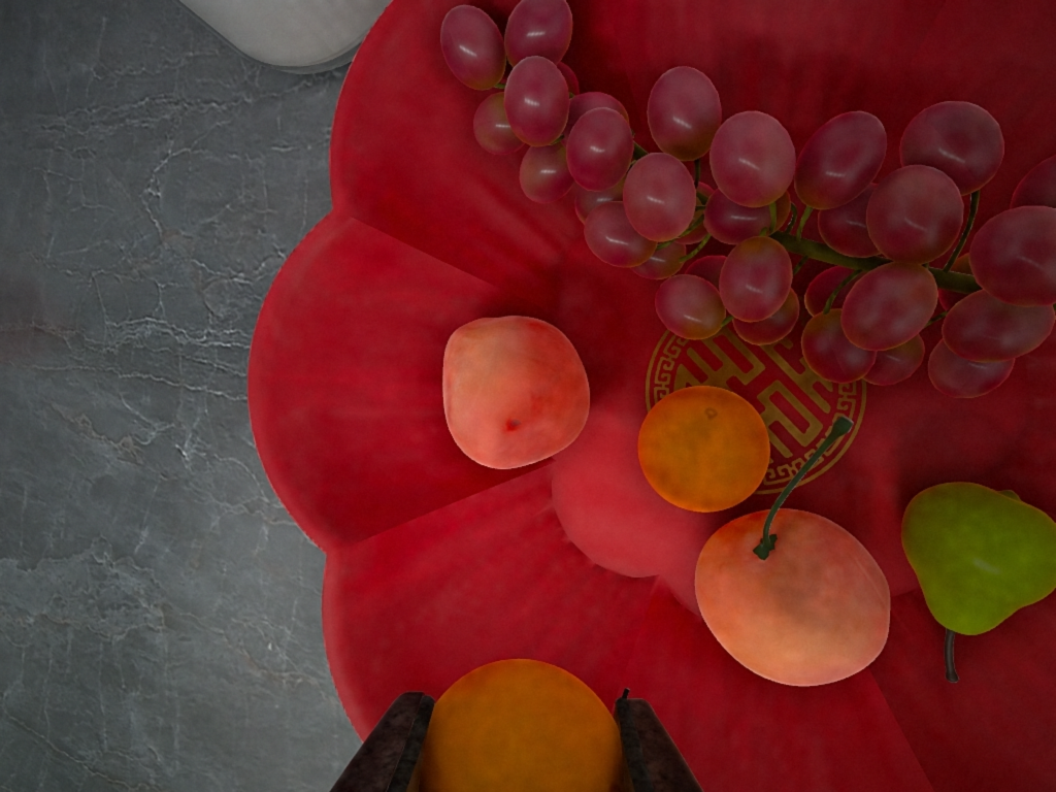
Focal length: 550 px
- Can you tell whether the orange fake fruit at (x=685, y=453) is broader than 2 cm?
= yes
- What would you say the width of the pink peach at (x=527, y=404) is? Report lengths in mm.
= 38
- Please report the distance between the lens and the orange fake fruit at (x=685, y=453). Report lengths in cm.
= 13.0
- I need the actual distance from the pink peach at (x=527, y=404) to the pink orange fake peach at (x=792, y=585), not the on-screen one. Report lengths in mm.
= 71
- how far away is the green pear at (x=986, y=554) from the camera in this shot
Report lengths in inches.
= 4.7
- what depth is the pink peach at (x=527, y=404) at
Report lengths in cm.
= 13.4
